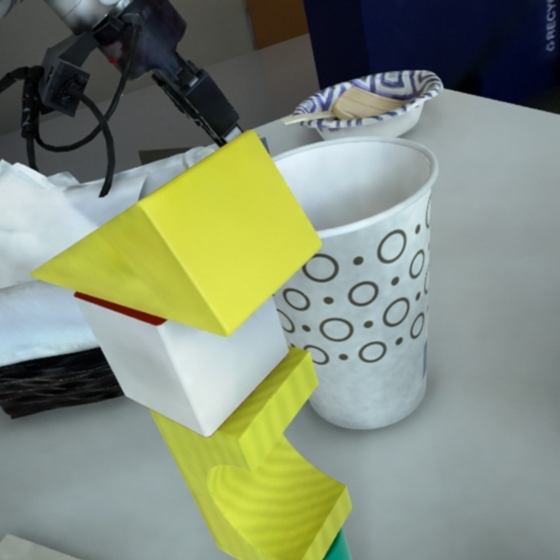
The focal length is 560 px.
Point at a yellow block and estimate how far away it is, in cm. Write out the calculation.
Position in the image: (159, 249)
Edges: (140, 200), (229, 335)
Size in the image = sqrt((229 - 140)^2 + (335 - 200)^2) = 162 px
Actual size: about 2.6 cm
Distance = focal length * actual size / size in the image = 560 * 2.6 / 162 = 9.0 cm
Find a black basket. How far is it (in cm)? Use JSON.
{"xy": [70, 389], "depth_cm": 32.5}
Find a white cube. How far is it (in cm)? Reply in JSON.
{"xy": [139, 347], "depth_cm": 11.3}
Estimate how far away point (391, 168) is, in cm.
25.1
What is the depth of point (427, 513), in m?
0.22
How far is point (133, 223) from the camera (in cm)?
9.1
